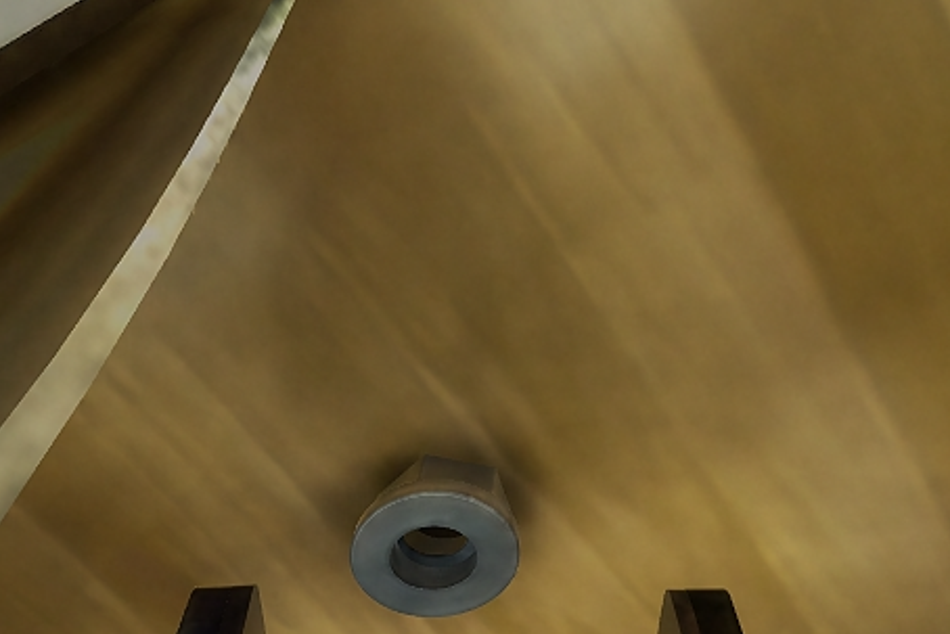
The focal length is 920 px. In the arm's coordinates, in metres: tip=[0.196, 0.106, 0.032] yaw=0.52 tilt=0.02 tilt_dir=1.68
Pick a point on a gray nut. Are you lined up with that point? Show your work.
Gray nut: at (427, 488)
Where the gripper would land: (460, 517)
Error right in the image ≈ -0.004 m
Error up in the image ≈ 0.005 m
Image right, in the arm's axes = (cos(yaw), sin(yaw)) = (cos(0.52), sin(0.52)) = (0.868, 0.497)
Image up, in the arm's axes = (-sin(yaw), cos(yaw)) = (-0.497, 0.868)
Move = error right × image right + error up × image up = -0.004 × (0.868, 0.497) + 0.005 × (-0.497, 0.868) = (-0.006, 0.002) m
Target = tip + move = (0.196, 0.106) + (-0.006, 0.002) = (0.190, 0.108) m
Length of the move = √((-0.006)² + 0.002²) = 0.006 m
Lined up (within 0.02 m)? 0.006 < 0.02, so yes
